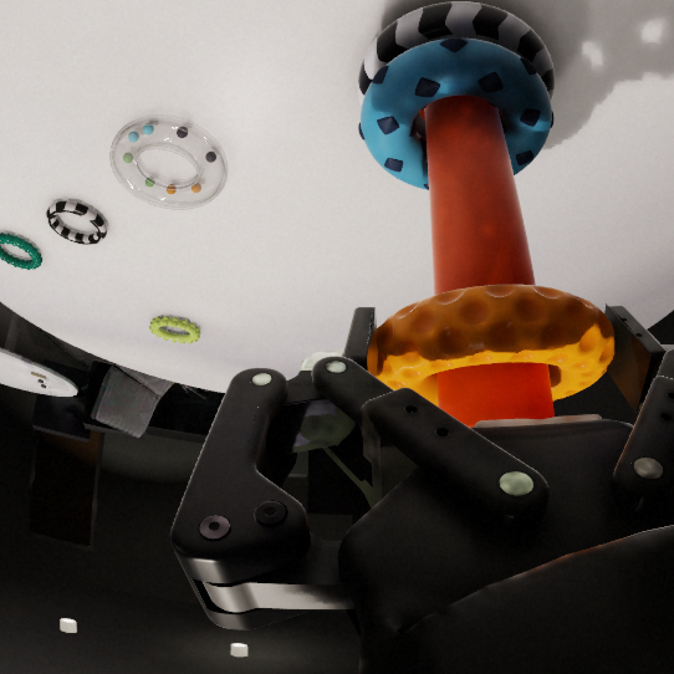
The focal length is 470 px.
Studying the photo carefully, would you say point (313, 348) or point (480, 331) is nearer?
point (480, 331)

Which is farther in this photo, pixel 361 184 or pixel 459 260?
pixel 361 184

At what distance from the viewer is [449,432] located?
0.09m

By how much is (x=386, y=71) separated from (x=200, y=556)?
0.19 metres

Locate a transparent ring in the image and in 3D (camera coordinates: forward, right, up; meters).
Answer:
[138, 180], at (0.294, -0.140, 0.103)

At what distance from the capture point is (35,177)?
1.039ft

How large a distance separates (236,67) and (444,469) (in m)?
0.24

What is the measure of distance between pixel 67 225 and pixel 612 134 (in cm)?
45.2

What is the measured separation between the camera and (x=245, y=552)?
0.07 m

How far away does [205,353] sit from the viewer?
2.238ft

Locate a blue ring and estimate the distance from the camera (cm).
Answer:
(445,69), 16.9 cm

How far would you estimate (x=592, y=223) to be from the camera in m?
0.34

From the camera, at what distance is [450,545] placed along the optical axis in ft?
0.23

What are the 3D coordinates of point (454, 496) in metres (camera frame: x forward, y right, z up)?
(0.080, 0.020, -0.029)

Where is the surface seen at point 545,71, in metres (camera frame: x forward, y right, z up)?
(0.188, 0.101, 0.129)

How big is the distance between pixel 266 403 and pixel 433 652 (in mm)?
73

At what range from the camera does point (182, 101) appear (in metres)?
0.25

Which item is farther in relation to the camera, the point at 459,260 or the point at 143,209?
the point at 143,209

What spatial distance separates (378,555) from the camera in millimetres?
70
